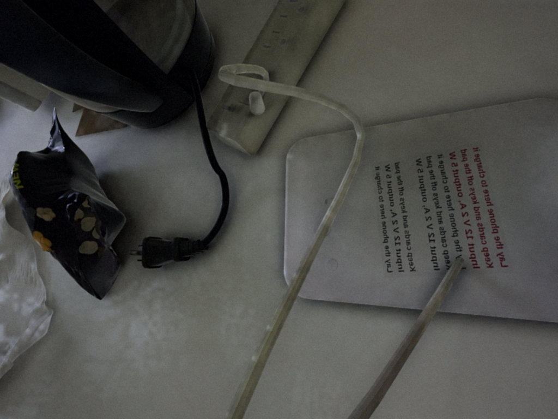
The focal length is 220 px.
estimated depth of the spot at pixel <143, 306> ... 0.200 meters.
the black popcorn bag at <50, 205> → the black power cord at <180, 252> length ... 0.106 meters.
point-to-point distance the spot at pixel <301, 409>–the spot at pixel <232, 181> ... 0.167 meters.
